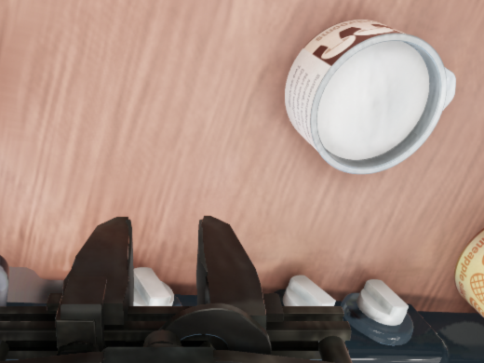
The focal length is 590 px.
the round container @ (370, 74) width, estimated - 6.5 centimeters
closer to viewer the stove knob @ (384, 302) vs the round container @ (370, 74) - the round container
